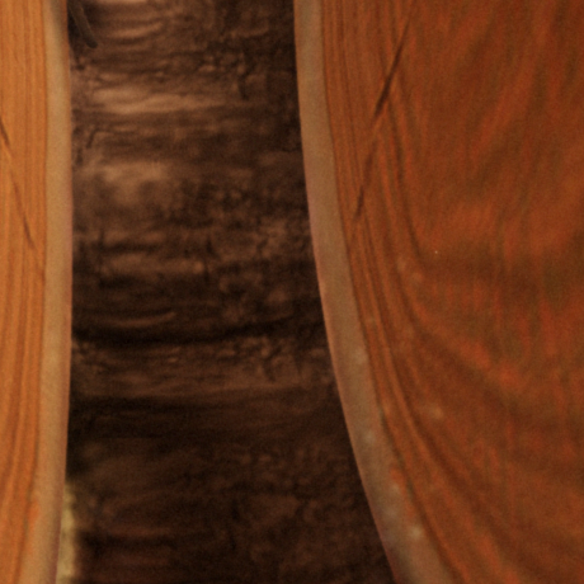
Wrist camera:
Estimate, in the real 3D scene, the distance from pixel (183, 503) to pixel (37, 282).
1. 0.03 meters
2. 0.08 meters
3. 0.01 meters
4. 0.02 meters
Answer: 2
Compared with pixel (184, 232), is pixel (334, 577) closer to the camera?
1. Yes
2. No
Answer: 1
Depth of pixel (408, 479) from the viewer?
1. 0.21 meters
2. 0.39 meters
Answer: 1
